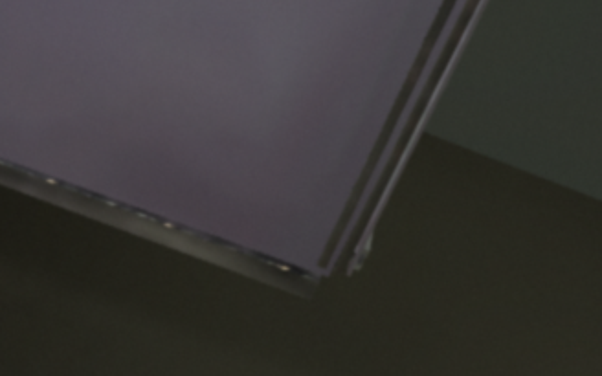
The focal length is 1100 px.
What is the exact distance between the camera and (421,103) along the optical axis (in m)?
1.037

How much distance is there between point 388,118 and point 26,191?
1.324ft

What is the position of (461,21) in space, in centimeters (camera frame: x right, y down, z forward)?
(14.3, -14.8, 98.0)

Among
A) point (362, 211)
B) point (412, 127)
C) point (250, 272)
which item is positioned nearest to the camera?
point (412, 127)

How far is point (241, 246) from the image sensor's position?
1.189 metres

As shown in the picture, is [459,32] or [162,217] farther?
[162,217]

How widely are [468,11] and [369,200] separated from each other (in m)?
0.234

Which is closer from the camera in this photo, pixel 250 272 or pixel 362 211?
pixel 362 211

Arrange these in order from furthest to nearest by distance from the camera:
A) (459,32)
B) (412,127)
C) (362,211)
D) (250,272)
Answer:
1. (250,272)
2. (362,211)
3. (412,127)
4. (459,32)

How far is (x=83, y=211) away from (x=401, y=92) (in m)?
0.378

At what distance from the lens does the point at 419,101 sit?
103.6 cm

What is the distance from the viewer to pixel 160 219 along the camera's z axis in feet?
3.867

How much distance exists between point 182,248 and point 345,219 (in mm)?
187

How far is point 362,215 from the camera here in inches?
44.39

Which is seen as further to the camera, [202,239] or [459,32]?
[202,239]

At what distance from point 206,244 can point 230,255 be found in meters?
0.028

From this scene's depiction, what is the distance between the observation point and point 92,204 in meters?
1.176

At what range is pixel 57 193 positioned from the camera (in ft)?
3.853

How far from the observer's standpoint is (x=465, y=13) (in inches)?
38.39

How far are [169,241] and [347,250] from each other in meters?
0.193

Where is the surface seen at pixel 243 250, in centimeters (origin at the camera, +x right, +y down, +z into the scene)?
(-6.2, 6.7, 118.6)

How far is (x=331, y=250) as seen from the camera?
1.162 meters

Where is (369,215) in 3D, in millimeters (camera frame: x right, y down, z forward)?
(70, 28, 1126)
